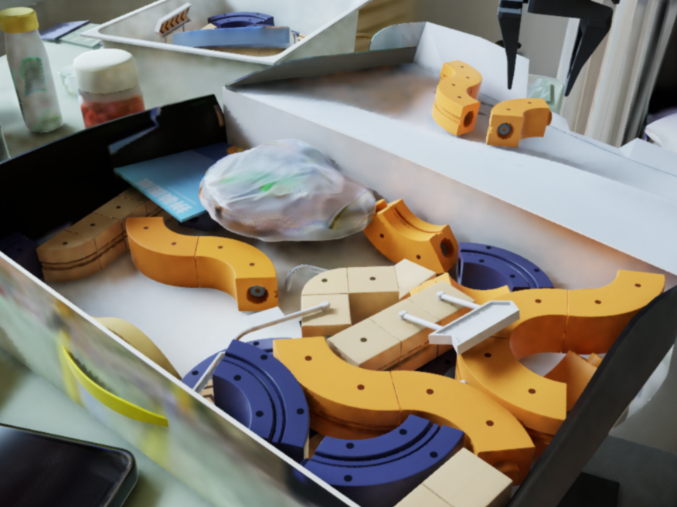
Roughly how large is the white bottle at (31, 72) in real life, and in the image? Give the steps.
True size ≈ 14.4 cm
Edges: (15, 7), (46, 131)
Size in the image = √((46 - 15)² + (131 - 7)²) = 128 px
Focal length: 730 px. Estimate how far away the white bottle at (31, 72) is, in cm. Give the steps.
Depth = focal length · true size / size in the image = 730 · 14.4 / 128 = 82.1 cm
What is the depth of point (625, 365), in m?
0.459
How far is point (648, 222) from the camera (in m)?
0.626
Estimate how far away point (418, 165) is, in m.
0.643
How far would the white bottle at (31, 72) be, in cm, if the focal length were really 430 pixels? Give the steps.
Depth = focal length · true size / size in the image = 430 · 14.4 / 128 = 48.4 cm
